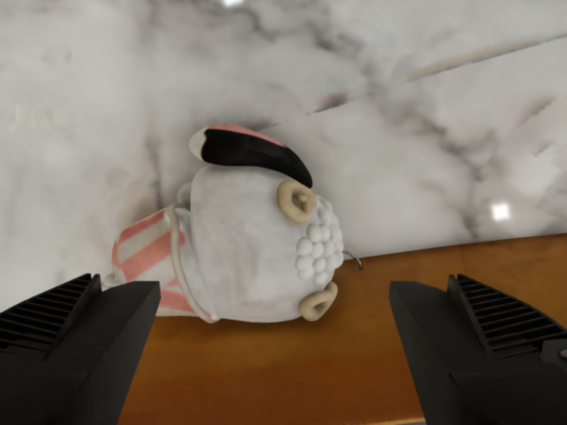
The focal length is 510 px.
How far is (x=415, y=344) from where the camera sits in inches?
5.79

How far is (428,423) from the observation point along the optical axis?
0.13 meters

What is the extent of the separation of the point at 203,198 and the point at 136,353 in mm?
88

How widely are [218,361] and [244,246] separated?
0.207 ft

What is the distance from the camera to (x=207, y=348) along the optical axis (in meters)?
0.26

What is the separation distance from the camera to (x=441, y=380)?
123 mm

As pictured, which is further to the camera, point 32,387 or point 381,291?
point 381,291

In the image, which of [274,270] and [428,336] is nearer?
[428,336]

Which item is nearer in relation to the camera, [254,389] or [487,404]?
[487,404]

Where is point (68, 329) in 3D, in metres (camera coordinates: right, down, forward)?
(-0.058, 0.032, 0.138)

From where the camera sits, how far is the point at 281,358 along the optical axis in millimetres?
241

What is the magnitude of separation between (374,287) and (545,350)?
0.15 metres

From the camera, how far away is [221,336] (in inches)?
10.27

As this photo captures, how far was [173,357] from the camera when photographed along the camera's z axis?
0.25 metres

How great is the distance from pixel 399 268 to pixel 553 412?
0.607 ft

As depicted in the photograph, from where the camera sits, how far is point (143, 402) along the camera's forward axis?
23.1 centimetres

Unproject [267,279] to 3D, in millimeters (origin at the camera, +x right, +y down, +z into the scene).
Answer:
(-7, 30, 229)
